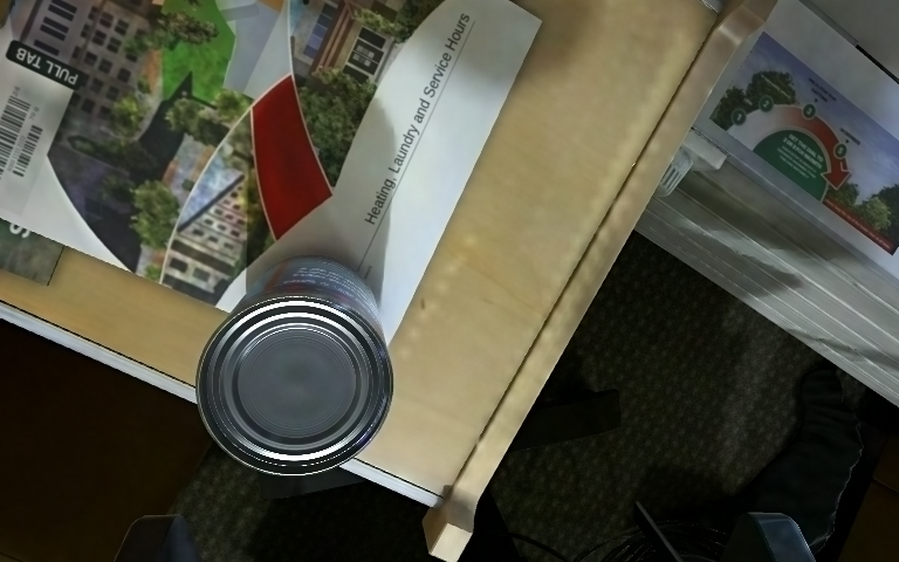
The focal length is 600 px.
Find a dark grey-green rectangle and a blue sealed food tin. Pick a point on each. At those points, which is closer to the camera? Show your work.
Dark grey-green rectangle: at (27, 247), depth ~ 31.1 cm
Blue sealed food tin: at (275, 368), depth ~ 23.3 cm
Depths: 23.3 < 31.1
Closer to the camera: blue sealed food tin
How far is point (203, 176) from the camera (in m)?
0.318
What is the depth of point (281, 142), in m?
0.322
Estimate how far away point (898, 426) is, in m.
1.283
